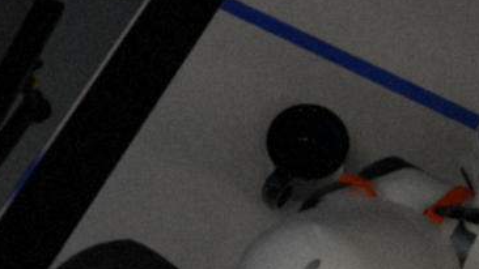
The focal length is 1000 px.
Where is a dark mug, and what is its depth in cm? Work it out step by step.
Position in the image: (293, 136)
Opposite edges: (268, 155), (344, 162)
Span in the image = √((344 − 268)² + (162 − 155)²) = 76 px
Physical span ≈ 9.3 cm
Distance = focal length × physical span / span in the image = 1000 × 9.3 / 76 = 122.4 cm
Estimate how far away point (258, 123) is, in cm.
135.0
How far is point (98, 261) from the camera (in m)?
0.551
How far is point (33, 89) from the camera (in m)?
1.184
